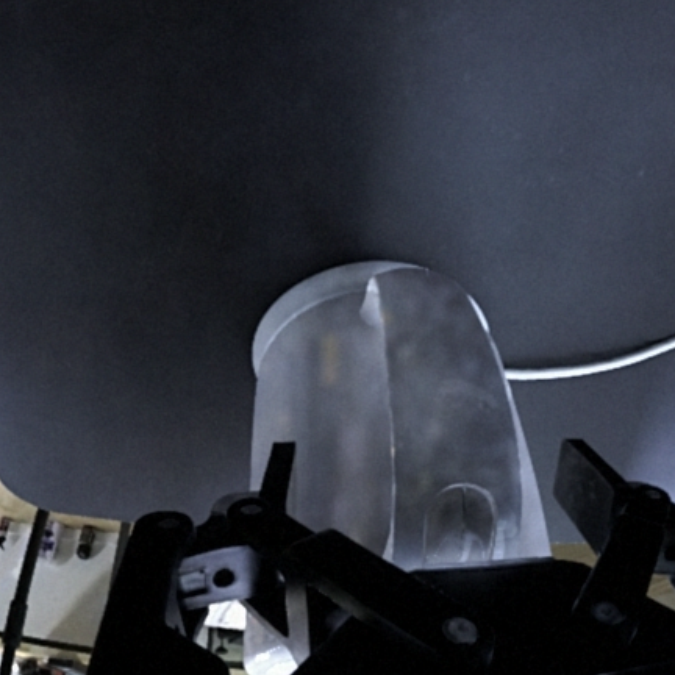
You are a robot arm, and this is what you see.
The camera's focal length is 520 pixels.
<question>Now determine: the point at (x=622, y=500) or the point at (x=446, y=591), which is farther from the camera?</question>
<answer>the point at (x=622, y=500)</answer>
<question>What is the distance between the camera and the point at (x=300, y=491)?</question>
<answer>17.1cm</answer>
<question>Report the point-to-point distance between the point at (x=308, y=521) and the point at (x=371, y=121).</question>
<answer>15.9cm</answer>
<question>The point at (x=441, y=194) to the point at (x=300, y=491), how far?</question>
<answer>14.5cm</answer>
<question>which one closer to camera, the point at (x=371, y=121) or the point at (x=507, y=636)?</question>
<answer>the point at (x=507, y=636)</answer>
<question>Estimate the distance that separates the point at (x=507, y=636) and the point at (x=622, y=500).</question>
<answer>6.8cm</answer>
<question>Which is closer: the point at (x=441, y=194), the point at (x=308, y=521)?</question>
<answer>the point at (x=308, y=521)</answer>
